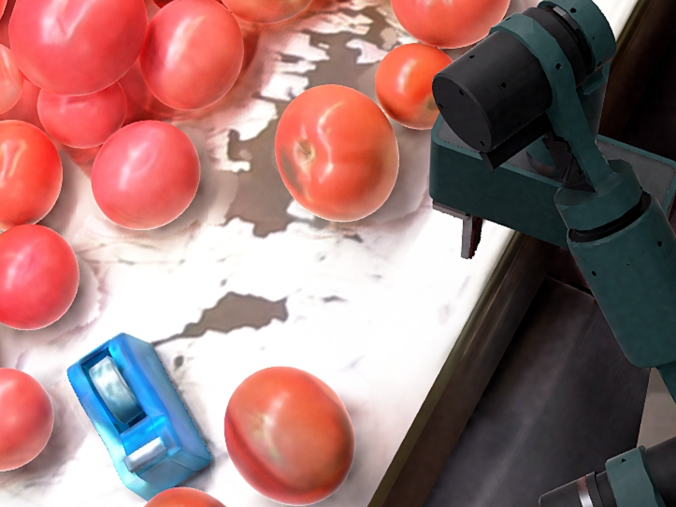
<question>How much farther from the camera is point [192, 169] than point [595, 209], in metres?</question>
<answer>0.41m</answer>
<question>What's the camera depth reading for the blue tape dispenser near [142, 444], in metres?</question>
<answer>1.92m</answer>
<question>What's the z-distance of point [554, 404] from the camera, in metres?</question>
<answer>2.04m</answer>
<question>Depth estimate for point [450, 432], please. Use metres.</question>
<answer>1.96m</answer>
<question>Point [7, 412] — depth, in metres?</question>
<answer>1.95m</answer>
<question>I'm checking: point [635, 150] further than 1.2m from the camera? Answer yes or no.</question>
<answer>Yes</answer>
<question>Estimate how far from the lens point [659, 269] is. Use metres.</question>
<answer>1.60m</answer>
